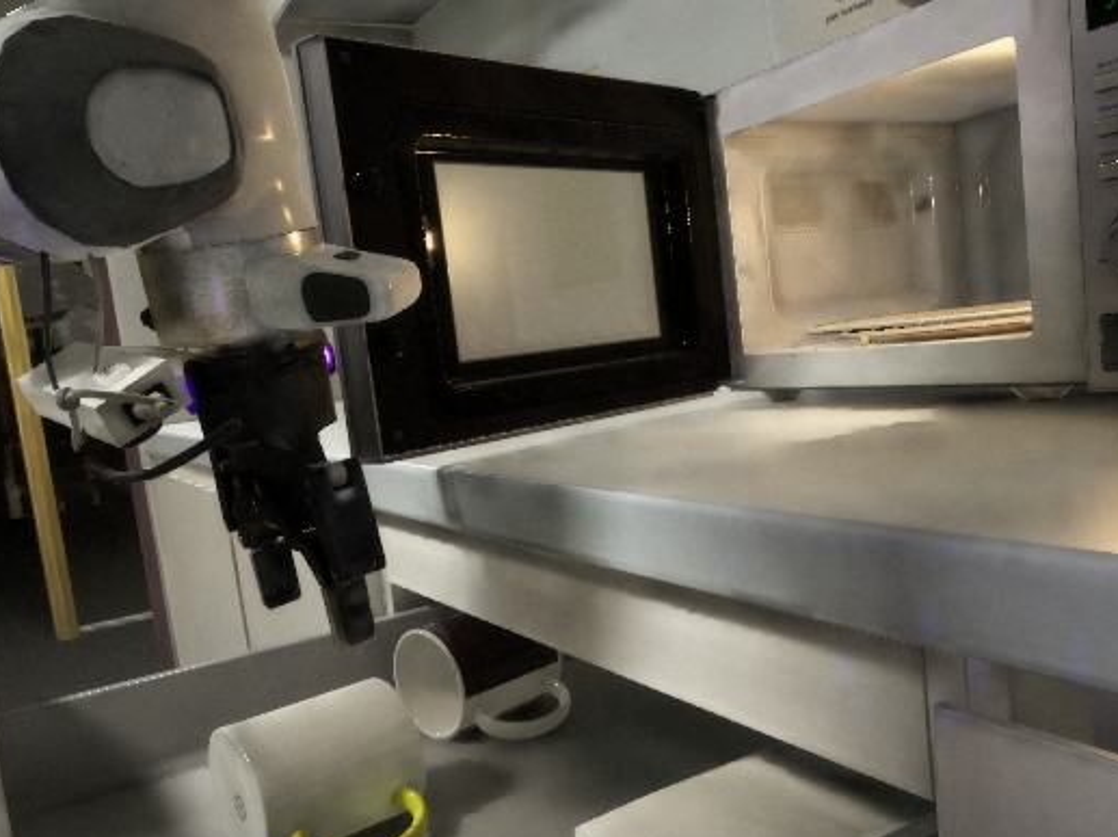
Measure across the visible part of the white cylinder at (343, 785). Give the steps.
Actual size ~ 12.1 cm
Edges: (222, 826), (425, 759)
Size in pixels = sqrt((425 - 222)**2 + (826 - 759)**2) = 214 px
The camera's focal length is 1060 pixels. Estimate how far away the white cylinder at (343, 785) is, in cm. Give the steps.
Depth = focal length * actual size / size in pixels = 1060 * 12.1 / 214 = 59.9 cm
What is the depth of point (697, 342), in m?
0.849
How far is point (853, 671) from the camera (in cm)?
40.9
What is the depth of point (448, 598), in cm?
75.7
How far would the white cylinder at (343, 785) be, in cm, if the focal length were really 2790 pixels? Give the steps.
Depth = focal length * actual size / size in pixels = 2790 * 12.1 / 214 = 157.8 cm
